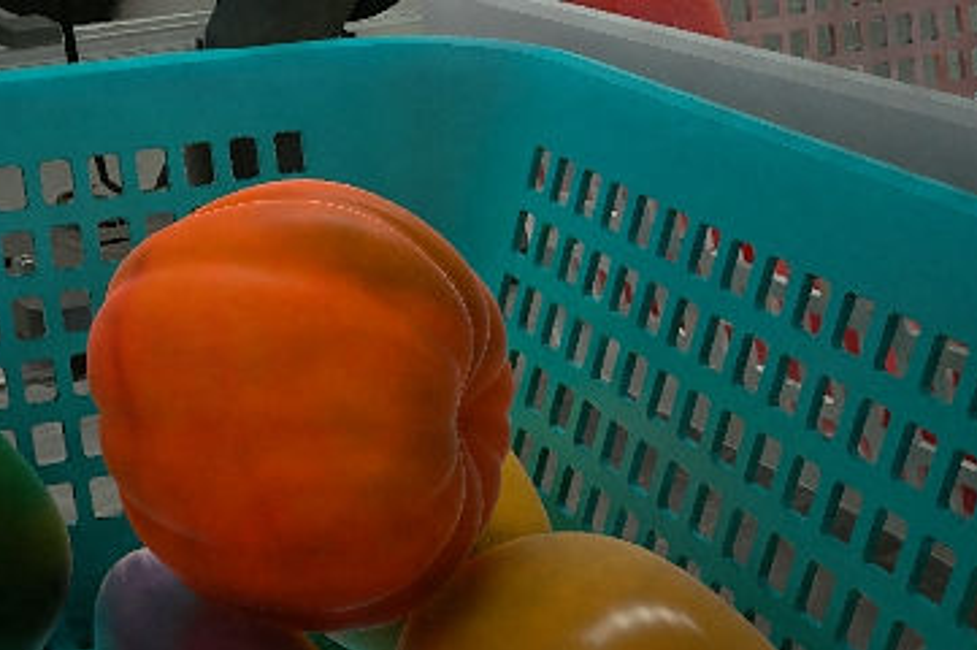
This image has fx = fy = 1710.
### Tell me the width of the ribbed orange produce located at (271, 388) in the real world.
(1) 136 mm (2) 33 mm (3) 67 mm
(3)

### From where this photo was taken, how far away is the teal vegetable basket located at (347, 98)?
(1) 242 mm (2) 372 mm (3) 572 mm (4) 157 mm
(2)

